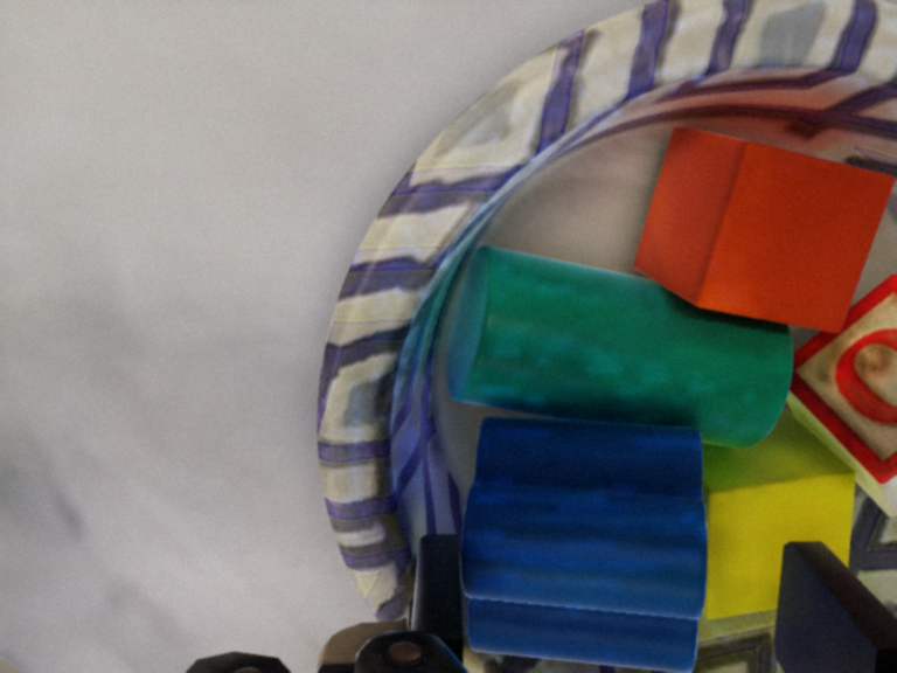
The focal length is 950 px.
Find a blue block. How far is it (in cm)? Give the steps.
Position in the image: (555, 500)
Edges: (461, 536), (707, 551)
Apparent size = sqrt((707 - 461)^2 + (551 - 536)^2) = 246 px
Physical size ≈ 4.0 cm
Depth = focal length * physical size / apparent size = 950 * 4.0 / 246 = 15.4 cm
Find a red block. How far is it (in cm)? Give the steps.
Position in the image: (809, 233)
Edges: (650, 205), (866, 258)
Apparent size = sqrt((866 - 650)^2 + (258 - 205)^2) = 222 px
Physical size ≈ 4.0 cm
Depth = focal length * physical size / apparent size = 950 * 4.0 / 222 = 17.1 cm
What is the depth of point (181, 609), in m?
0.213
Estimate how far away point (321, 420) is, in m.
0.163
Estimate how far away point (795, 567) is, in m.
0.154
